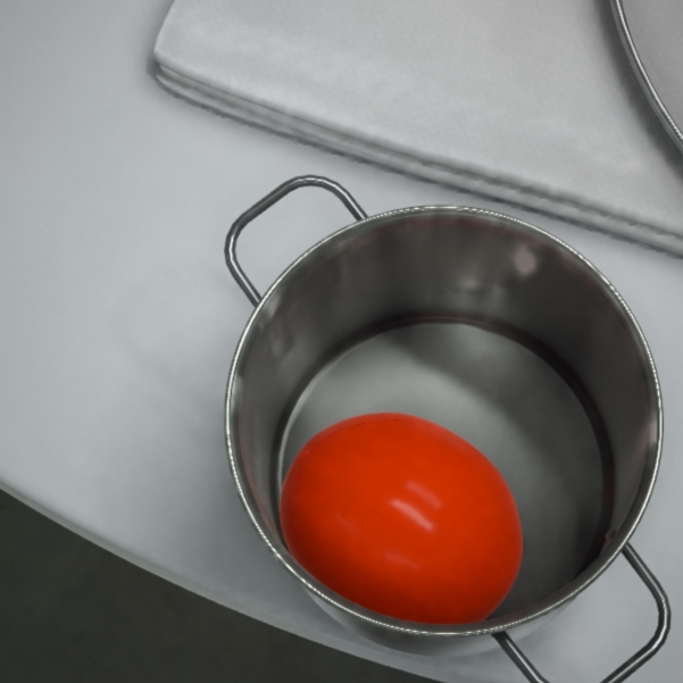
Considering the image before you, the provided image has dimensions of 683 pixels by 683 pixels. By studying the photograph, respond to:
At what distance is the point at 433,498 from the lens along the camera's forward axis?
1.111 feet

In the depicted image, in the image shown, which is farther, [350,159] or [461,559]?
[350,159]

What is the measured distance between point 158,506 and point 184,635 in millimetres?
706

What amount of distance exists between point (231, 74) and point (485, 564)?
157 millimetres

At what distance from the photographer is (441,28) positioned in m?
0.425

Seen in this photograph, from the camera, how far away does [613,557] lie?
32.3cm

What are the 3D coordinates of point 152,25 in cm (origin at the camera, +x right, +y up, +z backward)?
(-5.3, 8.8, -43.8)

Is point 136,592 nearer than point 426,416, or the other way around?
point 426,416

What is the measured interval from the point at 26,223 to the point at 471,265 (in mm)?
126

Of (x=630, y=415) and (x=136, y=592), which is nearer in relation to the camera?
(x=630, y=415)

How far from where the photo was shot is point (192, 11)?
429 mm

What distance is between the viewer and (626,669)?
0.324 m

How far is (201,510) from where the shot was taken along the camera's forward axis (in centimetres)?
39.7

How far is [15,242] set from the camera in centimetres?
42.0

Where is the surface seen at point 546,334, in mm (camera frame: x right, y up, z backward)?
(52, 2, -396)

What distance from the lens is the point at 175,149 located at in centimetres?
42.7

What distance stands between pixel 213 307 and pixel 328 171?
0.049m
